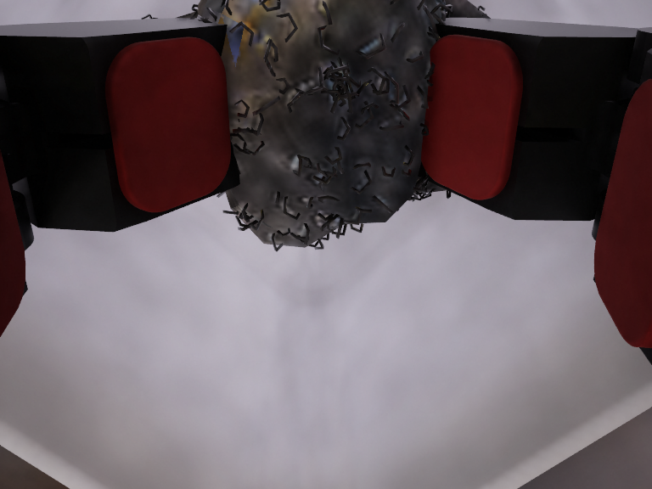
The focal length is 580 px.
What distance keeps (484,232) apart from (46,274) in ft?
0.417

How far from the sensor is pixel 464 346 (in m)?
0.154

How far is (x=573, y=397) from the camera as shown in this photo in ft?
0.393

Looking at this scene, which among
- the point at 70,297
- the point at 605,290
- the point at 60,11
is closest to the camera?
the point at 605,290

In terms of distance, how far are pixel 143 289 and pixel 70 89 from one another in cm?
7.9

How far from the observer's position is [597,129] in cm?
11.6

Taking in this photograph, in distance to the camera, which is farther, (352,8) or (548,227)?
(548,227)

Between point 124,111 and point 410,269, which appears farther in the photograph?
point 410,269

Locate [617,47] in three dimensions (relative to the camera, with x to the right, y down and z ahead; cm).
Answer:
(5.6, -3.8, 11.0)

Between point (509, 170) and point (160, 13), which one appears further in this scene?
point (160, 13)

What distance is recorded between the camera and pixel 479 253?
0.176m

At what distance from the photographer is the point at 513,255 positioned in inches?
6.44

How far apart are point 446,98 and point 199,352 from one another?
102 millimetres

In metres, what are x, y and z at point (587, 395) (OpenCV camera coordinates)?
(0.054, 0.031, 0.118)

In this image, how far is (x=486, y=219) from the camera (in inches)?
7.29

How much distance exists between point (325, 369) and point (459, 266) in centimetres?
5.7

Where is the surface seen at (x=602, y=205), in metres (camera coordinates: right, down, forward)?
(0.056, -0.008, 0.117)

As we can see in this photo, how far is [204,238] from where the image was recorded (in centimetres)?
21.3

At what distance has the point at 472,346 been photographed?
152 millimetres

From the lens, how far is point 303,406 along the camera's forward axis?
0.183 meters

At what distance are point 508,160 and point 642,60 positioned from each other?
3.0 cm

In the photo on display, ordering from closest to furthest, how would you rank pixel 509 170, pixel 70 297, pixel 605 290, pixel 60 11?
pixel 605 290, pixel 509 170, pixel 70 297, pixel 60 11

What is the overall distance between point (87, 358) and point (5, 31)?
76mm
